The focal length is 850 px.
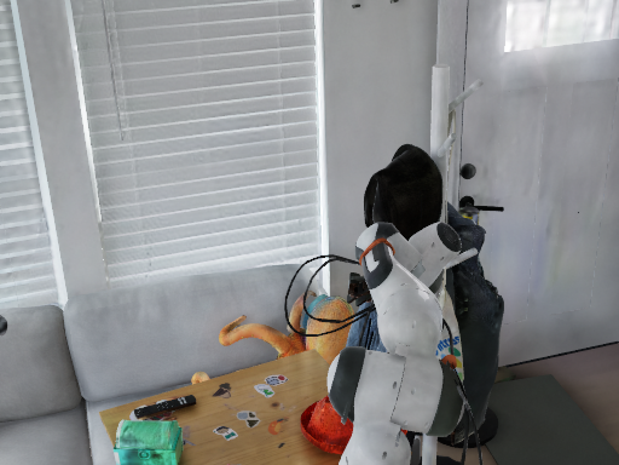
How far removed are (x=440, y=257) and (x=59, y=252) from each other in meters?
1.77

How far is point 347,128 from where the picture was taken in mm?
3187

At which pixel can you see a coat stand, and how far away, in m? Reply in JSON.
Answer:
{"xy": [440, 149], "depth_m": 1.986}

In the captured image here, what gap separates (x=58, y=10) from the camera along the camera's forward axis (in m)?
2.71

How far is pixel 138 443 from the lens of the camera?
1896 millimetres

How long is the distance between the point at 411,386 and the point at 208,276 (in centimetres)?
187.5

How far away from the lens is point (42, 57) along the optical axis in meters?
2.76

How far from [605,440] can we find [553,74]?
147.1 cm

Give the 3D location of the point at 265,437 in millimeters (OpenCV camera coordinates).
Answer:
(-105, 486, 2022)

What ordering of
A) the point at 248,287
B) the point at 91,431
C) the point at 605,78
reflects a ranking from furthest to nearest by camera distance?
the point at 605,78 → the point at 248,287 → the point at 91,431

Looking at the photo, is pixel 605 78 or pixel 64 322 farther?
pixel 605 78

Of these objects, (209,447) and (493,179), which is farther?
(493,179)

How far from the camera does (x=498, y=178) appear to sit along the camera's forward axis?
11.411ft

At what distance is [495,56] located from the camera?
324.6cm

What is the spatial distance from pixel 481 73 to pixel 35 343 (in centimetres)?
190.5

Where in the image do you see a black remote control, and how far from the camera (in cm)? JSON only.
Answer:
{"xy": [177, 402], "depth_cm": 213.4}

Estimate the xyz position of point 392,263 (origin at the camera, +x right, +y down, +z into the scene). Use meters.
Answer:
(0.148, 0.055, 1.525)

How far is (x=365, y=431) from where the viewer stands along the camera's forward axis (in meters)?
1.32

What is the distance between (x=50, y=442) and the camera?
284.9 cm
